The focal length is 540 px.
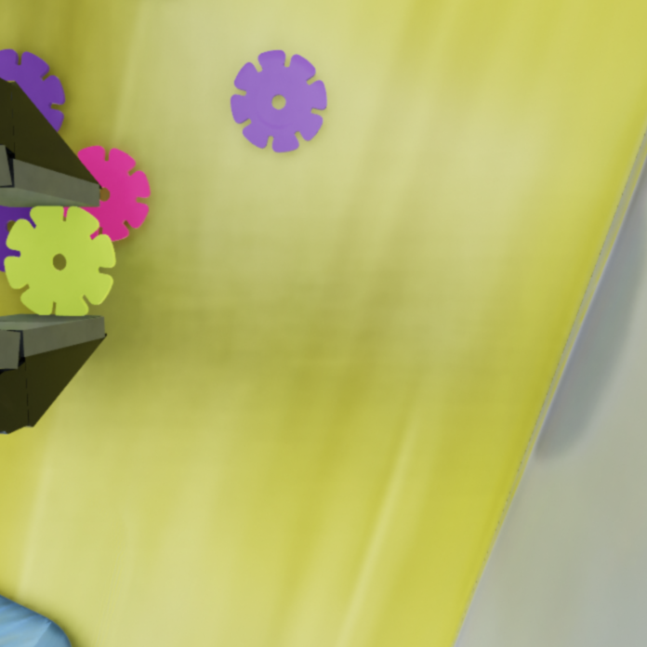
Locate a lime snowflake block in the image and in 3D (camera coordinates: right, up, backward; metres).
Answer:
(72, 293), at (-0.071, 0.008, -0.153)

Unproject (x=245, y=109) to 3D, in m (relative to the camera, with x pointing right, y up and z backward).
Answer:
(-0.026, 0.072, -0.186)

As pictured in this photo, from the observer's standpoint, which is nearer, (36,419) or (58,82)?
(36,419)

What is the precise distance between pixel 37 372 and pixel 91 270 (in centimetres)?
3.7

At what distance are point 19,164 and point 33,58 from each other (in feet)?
0.30

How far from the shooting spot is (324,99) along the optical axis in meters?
0.18

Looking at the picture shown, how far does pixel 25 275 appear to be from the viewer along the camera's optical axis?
0.15m

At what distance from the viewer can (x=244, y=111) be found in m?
0.19

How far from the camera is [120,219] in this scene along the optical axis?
191 mm

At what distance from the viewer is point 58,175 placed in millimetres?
132

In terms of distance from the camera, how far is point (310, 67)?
0.602ft

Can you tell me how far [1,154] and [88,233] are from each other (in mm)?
40

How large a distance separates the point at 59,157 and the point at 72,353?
4.9cm

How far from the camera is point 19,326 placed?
0.13 m

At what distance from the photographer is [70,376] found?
0.456ft

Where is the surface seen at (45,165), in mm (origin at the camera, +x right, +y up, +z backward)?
(-65, 37, -128)

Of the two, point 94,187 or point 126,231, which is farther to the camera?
point 126,231

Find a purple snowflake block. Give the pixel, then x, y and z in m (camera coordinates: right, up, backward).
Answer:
(251,105), at (-0.025, 0.074, -0.185)

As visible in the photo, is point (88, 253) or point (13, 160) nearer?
point (13, 160)
